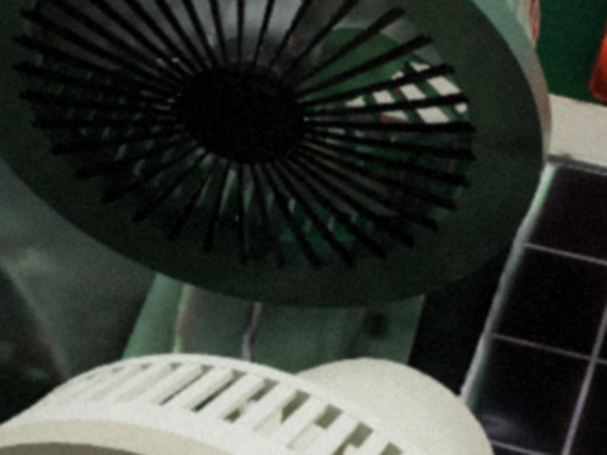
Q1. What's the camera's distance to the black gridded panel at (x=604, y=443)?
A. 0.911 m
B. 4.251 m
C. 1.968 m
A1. A

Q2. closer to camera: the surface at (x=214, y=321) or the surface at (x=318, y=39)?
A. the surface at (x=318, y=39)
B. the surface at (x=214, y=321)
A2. A

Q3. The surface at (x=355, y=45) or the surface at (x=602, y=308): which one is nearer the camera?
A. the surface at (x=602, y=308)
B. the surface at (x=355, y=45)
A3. B

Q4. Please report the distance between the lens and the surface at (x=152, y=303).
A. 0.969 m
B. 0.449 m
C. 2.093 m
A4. A

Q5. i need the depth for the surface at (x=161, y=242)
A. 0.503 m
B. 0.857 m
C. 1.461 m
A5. B

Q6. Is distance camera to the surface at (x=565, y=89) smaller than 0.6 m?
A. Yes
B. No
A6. B

